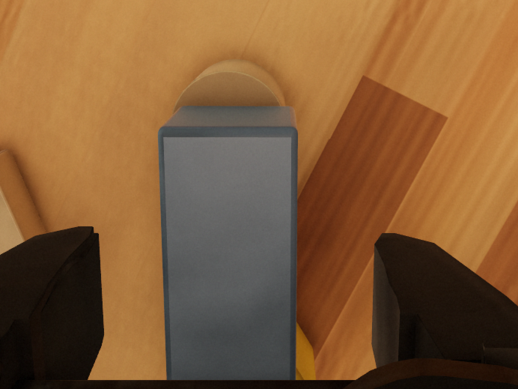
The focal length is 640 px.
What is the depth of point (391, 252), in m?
0.11
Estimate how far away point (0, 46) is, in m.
0.18
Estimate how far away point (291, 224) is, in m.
0.13
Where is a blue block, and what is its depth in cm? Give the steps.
Pixel: (223, 332)
Endpoints: (161, 242), (297, 242)
Span in pixels = 297 - 161 = 136 px
Real span ≈ 2.7 cm
Distance from the camera = focal length · real span / span in pixels = 640 · 2.7 / 136 = 12.7 cm
